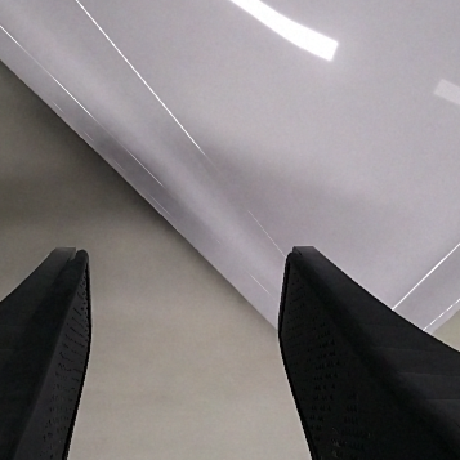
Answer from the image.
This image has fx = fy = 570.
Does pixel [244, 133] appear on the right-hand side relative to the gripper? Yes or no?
yes
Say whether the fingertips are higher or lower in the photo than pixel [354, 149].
The fingertips are lower in the photo.
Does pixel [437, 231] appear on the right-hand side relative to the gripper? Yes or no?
yes
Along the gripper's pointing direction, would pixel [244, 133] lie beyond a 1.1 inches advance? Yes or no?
yes
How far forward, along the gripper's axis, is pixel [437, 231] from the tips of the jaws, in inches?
Around 2.8 inches to go.
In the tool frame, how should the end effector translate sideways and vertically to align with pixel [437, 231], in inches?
The gripper should go 3.6 inches to the right and 1.0 inches down.
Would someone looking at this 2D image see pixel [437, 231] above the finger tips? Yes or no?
Yes.
